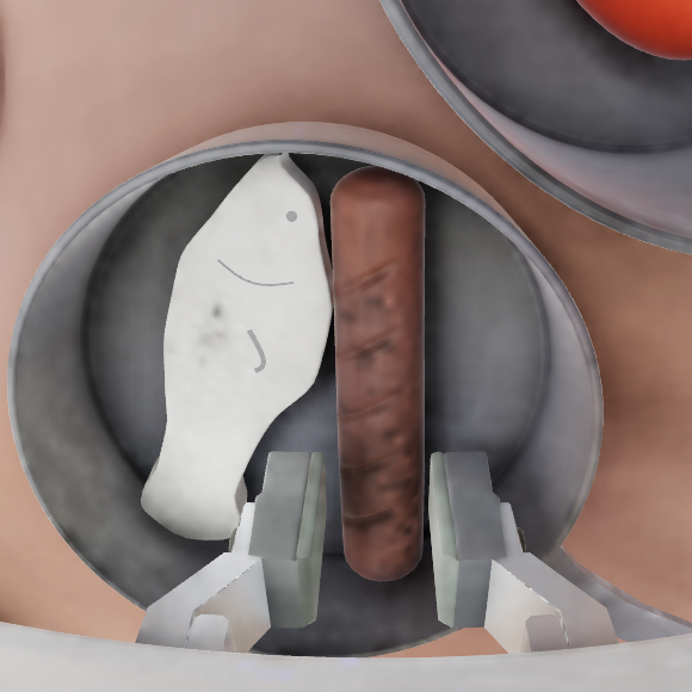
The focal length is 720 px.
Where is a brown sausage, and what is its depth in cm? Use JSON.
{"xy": [391, 347], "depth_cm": 14.5}
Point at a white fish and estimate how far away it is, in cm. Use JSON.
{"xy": [226, 351], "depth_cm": 15.2}
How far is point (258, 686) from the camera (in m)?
0.08
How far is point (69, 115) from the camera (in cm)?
15.6
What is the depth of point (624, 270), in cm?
16.6
